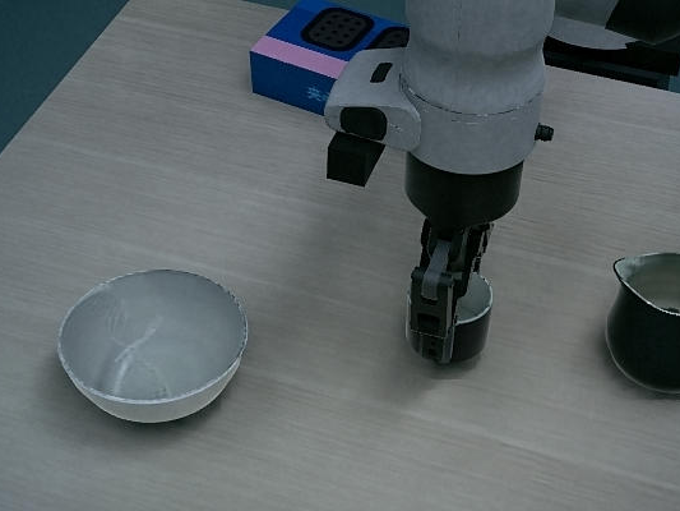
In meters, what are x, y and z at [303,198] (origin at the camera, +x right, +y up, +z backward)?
(-0.029, 0.044, -1.306)

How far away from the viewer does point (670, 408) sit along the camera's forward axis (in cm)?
114.7

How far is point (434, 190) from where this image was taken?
1.044 m

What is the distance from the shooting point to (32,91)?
2.860 m

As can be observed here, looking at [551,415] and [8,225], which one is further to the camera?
[8,225]

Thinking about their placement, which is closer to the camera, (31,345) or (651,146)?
(31,345)

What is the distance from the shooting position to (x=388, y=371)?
3.834 feet

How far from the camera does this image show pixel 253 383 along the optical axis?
115.7cm

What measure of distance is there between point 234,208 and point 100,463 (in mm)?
271

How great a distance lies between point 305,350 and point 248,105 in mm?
292

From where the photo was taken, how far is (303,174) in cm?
132.9

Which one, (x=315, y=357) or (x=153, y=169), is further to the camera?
(x=153, y=169)

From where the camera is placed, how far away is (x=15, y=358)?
3.843 ft

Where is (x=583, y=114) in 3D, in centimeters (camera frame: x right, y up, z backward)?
(20.3, 11.8, -139.4)

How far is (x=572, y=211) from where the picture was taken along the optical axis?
1.301 metres

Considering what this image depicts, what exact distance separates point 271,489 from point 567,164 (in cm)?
41.1

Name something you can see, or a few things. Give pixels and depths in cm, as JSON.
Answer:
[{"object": "black pitcher", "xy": [666, 353], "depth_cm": 112.2}, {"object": "white bowl", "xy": [158, 326], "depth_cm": 117.4}]

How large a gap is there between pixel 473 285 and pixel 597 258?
0.138 metres
